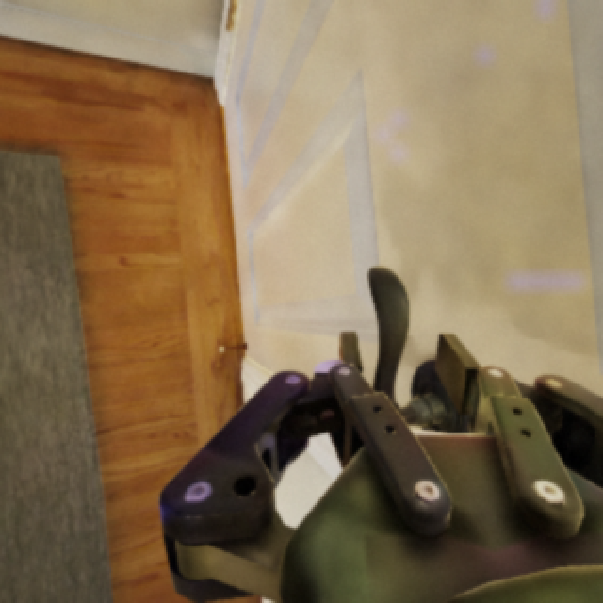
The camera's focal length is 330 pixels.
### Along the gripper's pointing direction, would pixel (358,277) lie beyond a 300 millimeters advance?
No.

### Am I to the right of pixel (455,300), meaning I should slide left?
No.

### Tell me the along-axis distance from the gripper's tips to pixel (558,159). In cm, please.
Approximately 1.2 centimeters.

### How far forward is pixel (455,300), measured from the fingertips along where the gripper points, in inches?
Approximately 2.2 inches.

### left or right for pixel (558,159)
Right.

